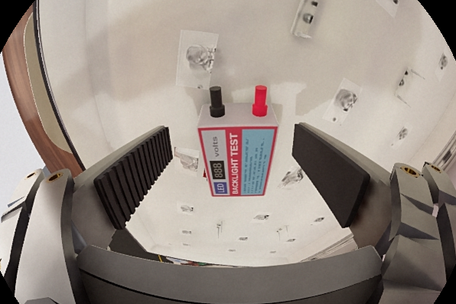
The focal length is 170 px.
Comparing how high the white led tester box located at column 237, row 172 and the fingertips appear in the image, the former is lower.
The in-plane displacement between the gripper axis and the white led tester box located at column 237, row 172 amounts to 0.5 centimetres right and 3.9 centimetres down.
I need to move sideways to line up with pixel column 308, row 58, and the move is 5.6 centimetres right.
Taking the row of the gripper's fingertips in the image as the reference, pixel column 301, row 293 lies below it.
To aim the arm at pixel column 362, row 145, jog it 15.3 centimetres right and 1.8 centimetres down.
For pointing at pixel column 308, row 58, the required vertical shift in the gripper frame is up.
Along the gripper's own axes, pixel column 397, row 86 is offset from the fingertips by 16.6 centimetres right, 5.6 centimetres up and 2.0 centimetres forward.
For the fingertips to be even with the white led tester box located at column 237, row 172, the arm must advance 2.2 centimetres.
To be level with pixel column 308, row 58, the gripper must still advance 1.8 centimetres.
